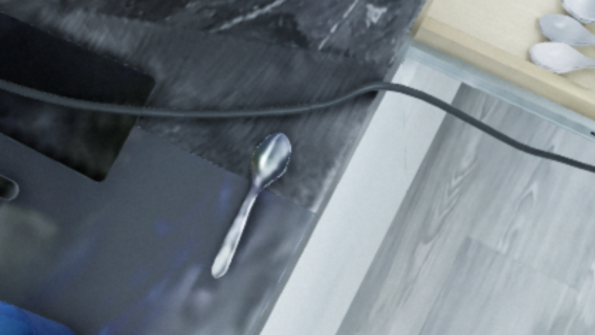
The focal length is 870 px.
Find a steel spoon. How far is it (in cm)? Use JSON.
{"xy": [271, 146], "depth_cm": 76.3}
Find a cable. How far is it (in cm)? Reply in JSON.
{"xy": [317, 105], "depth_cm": 76.8}
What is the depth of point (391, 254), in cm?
160.8
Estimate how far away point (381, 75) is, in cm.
78.1
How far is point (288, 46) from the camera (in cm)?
79.0
